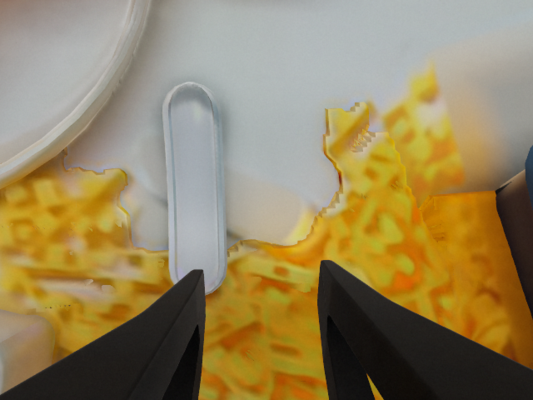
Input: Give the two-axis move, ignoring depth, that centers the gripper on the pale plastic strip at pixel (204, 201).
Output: 1.9 centimetres left, 0.0 centimetres up
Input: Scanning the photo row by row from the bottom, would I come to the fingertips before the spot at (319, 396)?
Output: no
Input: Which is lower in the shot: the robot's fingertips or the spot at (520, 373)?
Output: the spot at (520, 373)
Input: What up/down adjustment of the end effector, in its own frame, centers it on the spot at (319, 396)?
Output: 5.4 centimetres down
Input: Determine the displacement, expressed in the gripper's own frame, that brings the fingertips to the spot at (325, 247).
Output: 2.3 centimetres right, 1.4 centimetres down, 4.0 centimetres forward
